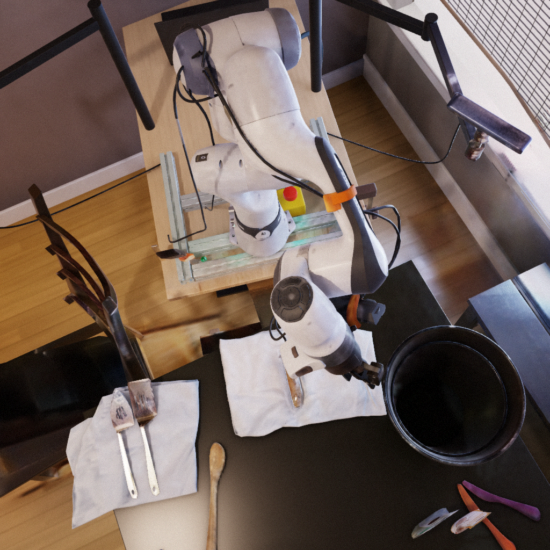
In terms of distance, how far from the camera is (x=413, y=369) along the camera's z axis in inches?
51.65

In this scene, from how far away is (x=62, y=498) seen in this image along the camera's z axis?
6.779 ft

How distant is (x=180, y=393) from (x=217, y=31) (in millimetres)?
873

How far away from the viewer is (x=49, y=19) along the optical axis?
70.44 inches

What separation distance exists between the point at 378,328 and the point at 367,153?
4.268 ft

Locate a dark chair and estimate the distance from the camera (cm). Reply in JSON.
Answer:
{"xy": [44, 397], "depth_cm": 175.4}

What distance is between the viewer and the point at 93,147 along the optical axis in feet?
7.742

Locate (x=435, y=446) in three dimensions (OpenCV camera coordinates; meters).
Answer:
(0.382, 0.407, 1.321)

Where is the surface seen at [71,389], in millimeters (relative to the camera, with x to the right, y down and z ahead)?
(-643, 362, 1757)

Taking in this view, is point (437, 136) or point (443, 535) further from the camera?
point (437, 136)

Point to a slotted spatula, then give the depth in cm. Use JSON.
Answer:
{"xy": [117, 401], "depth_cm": 138.1}

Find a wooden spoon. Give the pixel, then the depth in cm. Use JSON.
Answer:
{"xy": [216, 456], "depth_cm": 134.6}

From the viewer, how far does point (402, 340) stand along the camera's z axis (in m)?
1.429

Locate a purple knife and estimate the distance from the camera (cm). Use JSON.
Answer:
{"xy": [530, 510], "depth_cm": 125.5}

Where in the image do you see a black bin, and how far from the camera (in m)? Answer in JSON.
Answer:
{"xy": [435, 404], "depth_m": 1.357}

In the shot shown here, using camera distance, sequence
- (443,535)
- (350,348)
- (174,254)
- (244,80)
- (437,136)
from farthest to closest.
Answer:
(437,136), (174,254), (443,535), (350,348), (244,80)

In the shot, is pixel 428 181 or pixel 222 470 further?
pixel 428 181

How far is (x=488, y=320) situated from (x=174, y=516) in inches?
43.14

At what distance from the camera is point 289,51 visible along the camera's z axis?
2.998 feet

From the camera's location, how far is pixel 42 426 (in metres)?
1.720

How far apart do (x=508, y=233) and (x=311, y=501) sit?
51.72 inches

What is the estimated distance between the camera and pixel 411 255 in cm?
233.0
